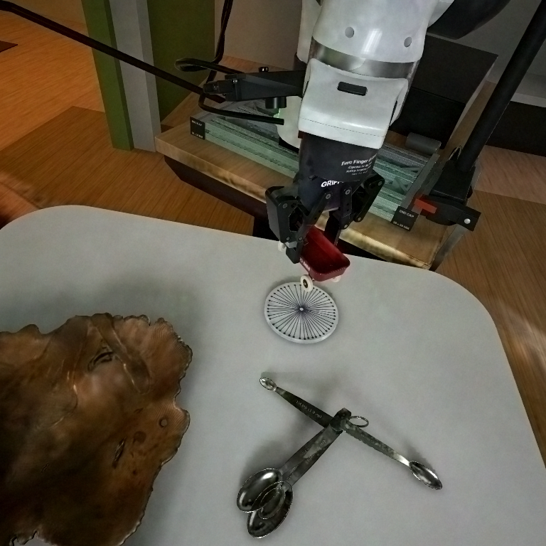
Give me the direct distance from point 151,542 to the toy cart at 318,248. Give it in m. Number only.
0.343
Does point 230,105 lie farther from the camera than the white round coaster at 291,313? (yes/no)
yes
The toy cart at 318,248 or point 375,253: which one is nearer the camera?
toy cart at 318,248
Is the gap between the camera and point 309,393 smaller than 0.33 m? (yes/no)
no
